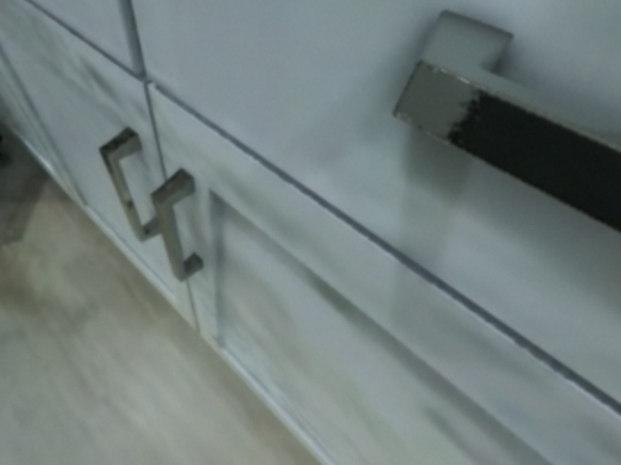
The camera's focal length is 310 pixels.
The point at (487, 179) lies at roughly 10.3 cm from the camera.
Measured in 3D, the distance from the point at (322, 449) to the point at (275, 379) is 16.6 cm.
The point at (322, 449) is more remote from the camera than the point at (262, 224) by 35.2 cm.
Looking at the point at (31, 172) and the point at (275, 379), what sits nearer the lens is the point at (275, 379).
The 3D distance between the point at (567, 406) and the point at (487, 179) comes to 10.3 cm.
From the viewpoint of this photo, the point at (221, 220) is 25.9 cm away.
